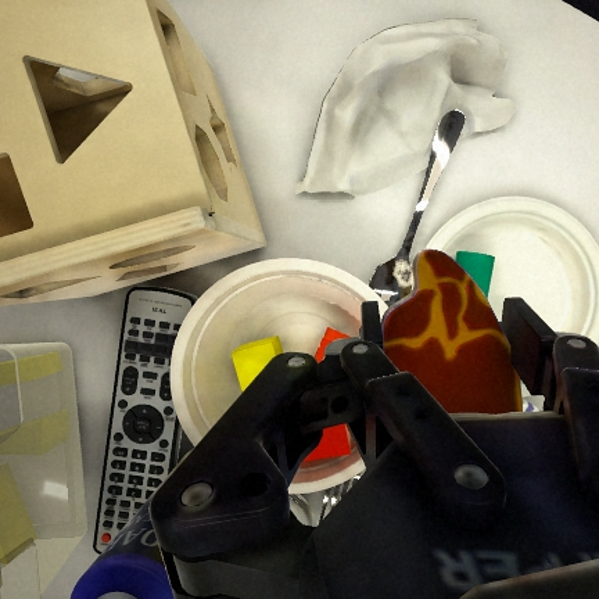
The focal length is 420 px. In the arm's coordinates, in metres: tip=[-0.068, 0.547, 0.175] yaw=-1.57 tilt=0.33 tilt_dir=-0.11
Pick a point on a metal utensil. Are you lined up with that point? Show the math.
Metal utensil: at (384, 279)
Spot straight below the gripper: (394, 294)
Error right in the image ≈ -0.008 m
Error up in the image ≈ 0.012 m
Image right, in the arm's axes = (cos(yaw), sin(yaw)) = (cos(-1.57), sin(-1.57)) = (0.001, -1.000)
Image up, in the arm's axes = (-sin(yaw), cos(yaw)) = (1.000, 0.001)
Move = error right × image right + error up × image up = -0.008 × (0.001, -1.000) + 0.012 × (1.000, 0.001) = (0.012, 0.008) m
Goal = tip + move = (-0.068, 0.547) + (0.012, 0.008) = (-0.056, 0.555) m
Distance to move = √(0.012² + 0.008²) = 0.014 m
Lined up (within 0.02 m)? 0.014 < 0.02, so yes
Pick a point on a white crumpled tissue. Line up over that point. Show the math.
White crumpled tissue: at (373, 111)
Spot straight below the gripper: (394, 294)
Error right in the image ≈ -0.014 m
Error up in the image ≈ 0.132 m
Image right, in the arm's axes = (cos(yaw), sin(yaw)) = (cos(-1.57), sin(-1.57)) = (0.001, -1.000)
Image up, in the arm's axes = (-sin(yaw), cos(yaw)) = (1.000, 0.001)
Move = error right × image right + error up × image up = -0.014 × (0.001, -1.000) + 0.132 × (1.000, 0.001) = (0.132, 0.014) m
Goal = tip + move = (-0.068, 0.547) + (0.132, 0.014) = (0.064, 0.561) m
Distance to move = √(0.132² + 0.014²) = 0.133 m
Already lined up (within 0.02 m)? 0.133 ≥ 0.02, so no
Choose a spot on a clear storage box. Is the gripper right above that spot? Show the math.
Clear storage box: at (36, 456)
Spot straight below the gripper: (394, 294)
Error right in the image ≈ -0.241 m
Error up in the image ≈ -0.095 m
Image right, in the arm's axes = (cos(yaw), sin(yaw)) = (cos(-1.57), sin(-1.57)) = (0.001, -1.000)
Image up, in the arm's axes = (-sin(yaw), cos(yaw)) = (1.000, 0.001)
Move = error right × image right + error up × image up = -0.241 × (0.001, -1.000) + (-0.095) × (1.000, 0.001) = (-0.095, 0.241) m
Goal = tip + move = (-0.068, 0.547) + (-0.095, 0.241) = (-0.163, 0.788) m
Distance to move = √((-0.095)² + 0.241²) = 0.259 m
Lined up (within 0.02 m)? 0.259 ≥ 0.02, so no
